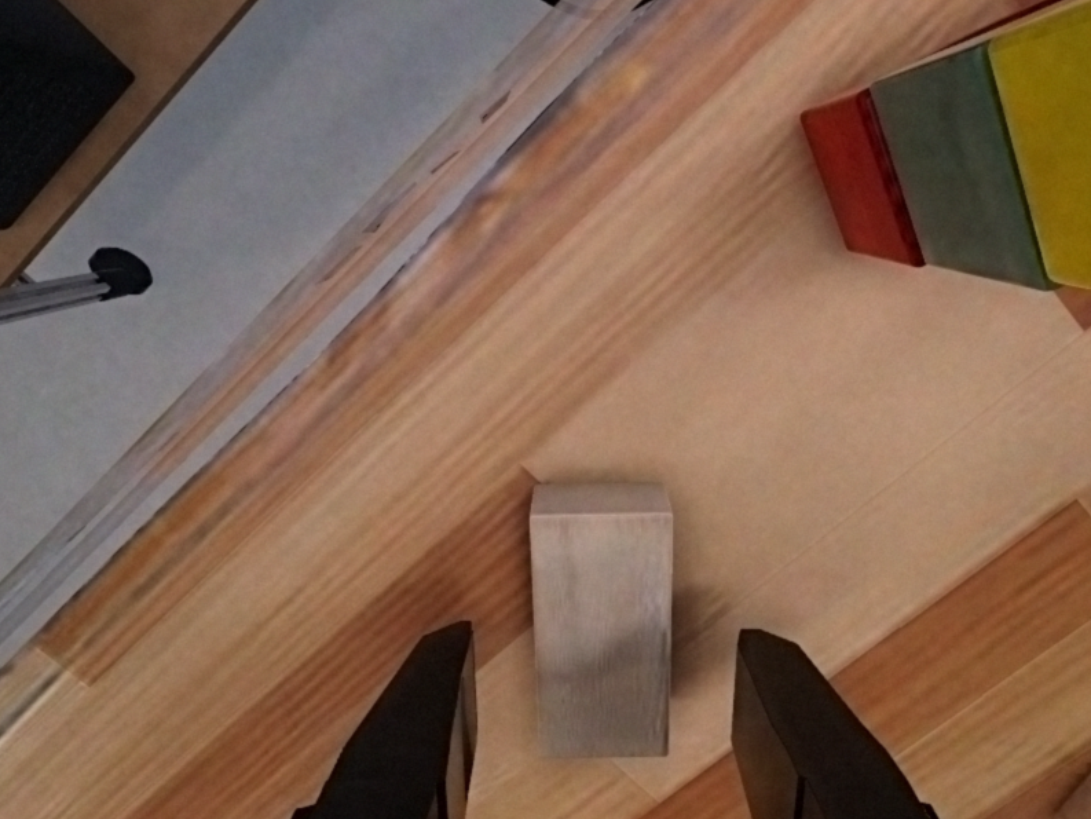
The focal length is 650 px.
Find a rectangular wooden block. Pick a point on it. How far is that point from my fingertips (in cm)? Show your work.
Where the fingertips would meet: pixel (604, 671), depth ≈ 13.2 cm
Rectangular wooden block: pixel (626, 708), depth ≈ 14.1 cm
Forward = object depth - fingertip depth = 14.1 - 13.2 = 0.9 cm
Right of the fingertips ≈ 0.5 cm
Down from the fingertips ≈ 1.3 cm
Straight-line distance = √(forward² + right² + down²) = √(0.9² + 0.5² + 1.3²) = 1.7 cm
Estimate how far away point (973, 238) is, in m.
0.087
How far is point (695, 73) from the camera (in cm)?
12.5
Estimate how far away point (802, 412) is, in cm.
14.1
